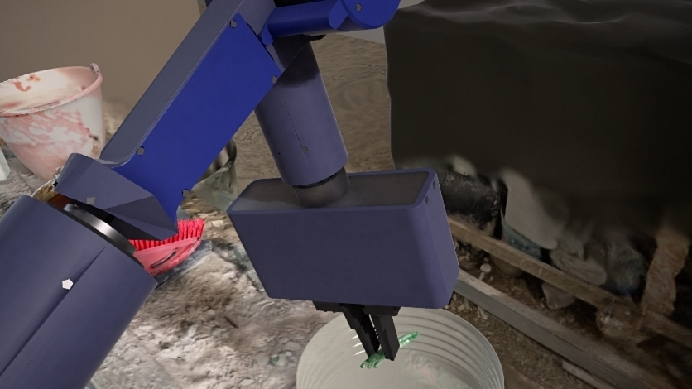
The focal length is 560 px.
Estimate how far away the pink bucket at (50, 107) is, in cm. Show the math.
Real span ≈ 19.8 cm
Opposite edges: (4, 141), (101, 97)
Span in the image = √((101 − 4)² + (141 − 97)²) = 107 px
Depth = focal length × real span ÷ span in the image = 560 × 19.8 ÷ 107 = 103.6 cm
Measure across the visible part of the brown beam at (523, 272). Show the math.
Real span ≈ 10.4 cm
Opposite edges: (517, 286), (532, 256)
Span in the image = √((532 − 517)² + (286 − 256)²) = 34 px
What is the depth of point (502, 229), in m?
1.792
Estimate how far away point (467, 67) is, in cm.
163.3
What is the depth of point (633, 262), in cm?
148.8
